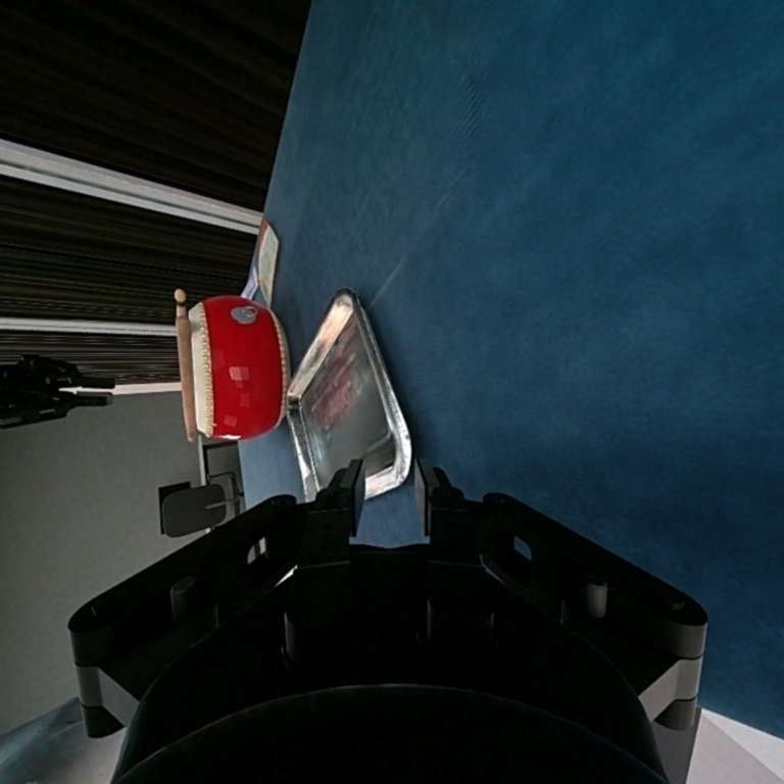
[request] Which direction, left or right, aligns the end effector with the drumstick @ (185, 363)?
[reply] Going by the photo, left.
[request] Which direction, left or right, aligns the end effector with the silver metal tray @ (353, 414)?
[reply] Should be left.
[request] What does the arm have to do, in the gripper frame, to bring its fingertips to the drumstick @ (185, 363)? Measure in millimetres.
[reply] In the end effector's own frame, reaching the drumstick @ (185, 363) takes a move of 287 mm left, 56 mm up and 259 mm forward.
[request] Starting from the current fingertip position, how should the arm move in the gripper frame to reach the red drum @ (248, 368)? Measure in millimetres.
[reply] Head 192 mm left, 51 mm up and 245 mm forward.
